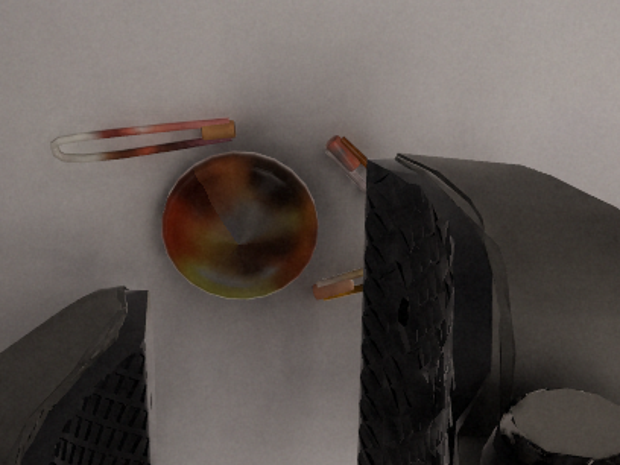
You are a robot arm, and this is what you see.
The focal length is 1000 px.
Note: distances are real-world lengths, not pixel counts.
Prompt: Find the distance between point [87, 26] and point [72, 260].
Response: 1.2 inches

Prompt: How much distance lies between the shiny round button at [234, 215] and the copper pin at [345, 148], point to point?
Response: 0.6 inches

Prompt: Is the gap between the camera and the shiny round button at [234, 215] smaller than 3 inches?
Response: No

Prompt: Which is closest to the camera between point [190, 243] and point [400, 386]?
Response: Point [400, 386]

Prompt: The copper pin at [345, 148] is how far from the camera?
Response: 4.8 inches

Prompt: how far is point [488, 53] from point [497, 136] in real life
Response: 0.4 inches

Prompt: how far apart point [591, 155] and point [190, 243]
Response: 2.0 inches

